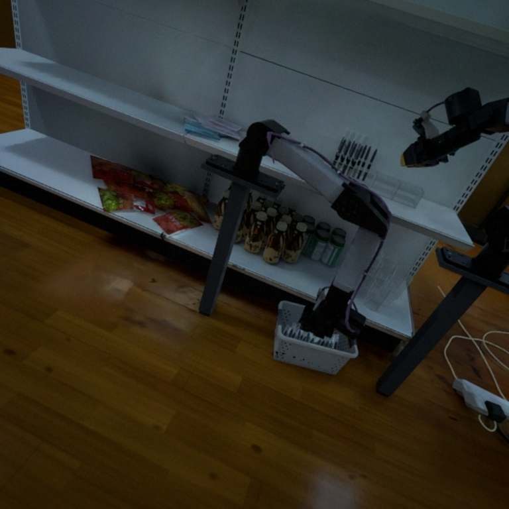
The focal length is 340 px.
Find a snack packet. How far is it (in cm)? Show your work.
Position in the image: (115, 202)
Opposite edges: (100, 199), (133, 199)
Size in pixels = 133 - 100 = 33 px
True size ≈ 11.7 cm
Depth = focal length × true size / size in pixels = 340 × 11.7 / 33 = 120.5 cm
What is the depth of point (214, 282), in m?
1.060
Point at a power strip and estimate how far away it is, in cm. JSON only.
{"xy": [470, 391], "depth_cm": 115.7}
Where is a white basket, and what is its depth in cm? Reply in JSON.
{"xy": [319, 358], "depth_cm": 104.1}
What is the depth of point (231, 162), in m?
0.894
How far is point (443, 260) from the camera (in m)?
0.801
